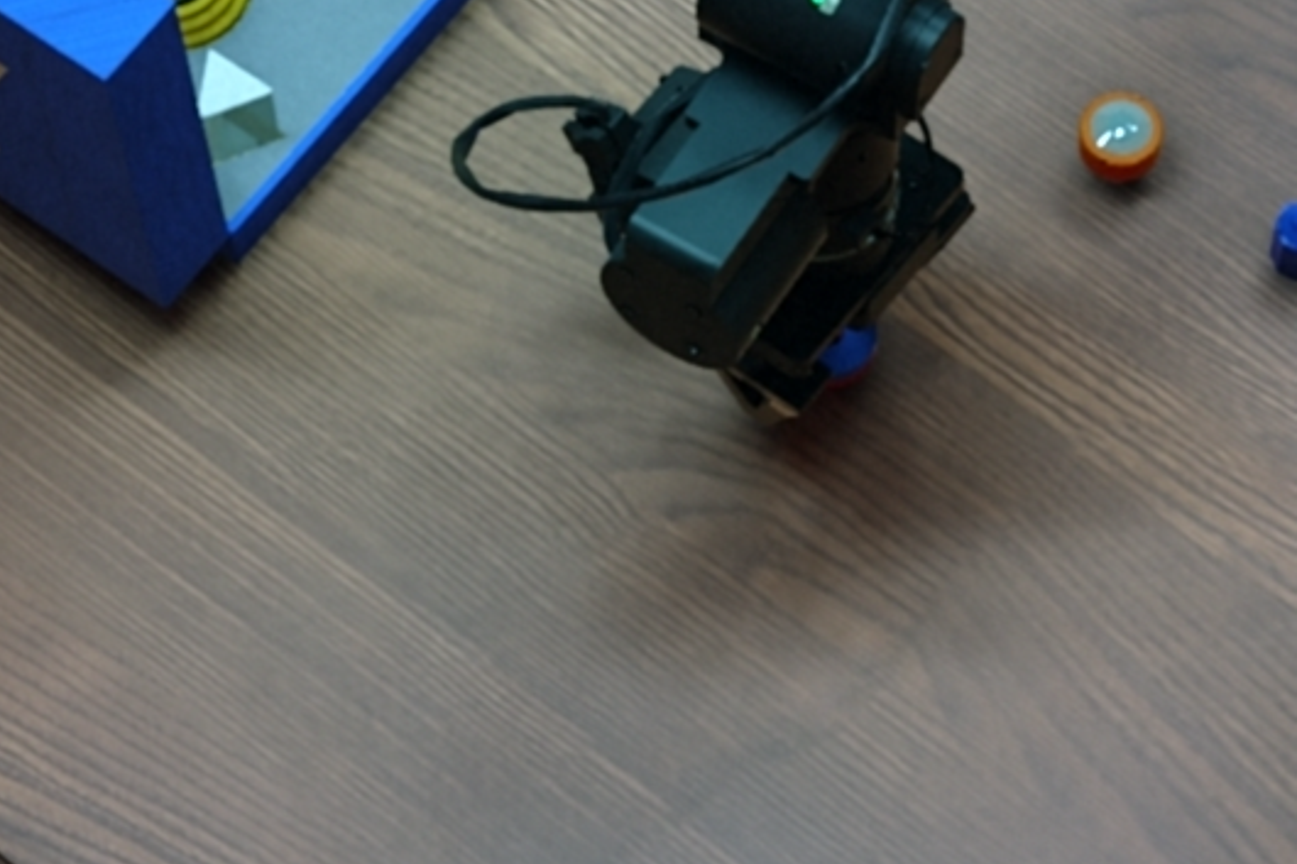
Can you estimate how wide the short orange cylinder at pixel (1112, 121) actually is? I need it in feet.

0.1

Estimate the camera's range to the prism at pixel (250, 116). I need it in feet.

6.3

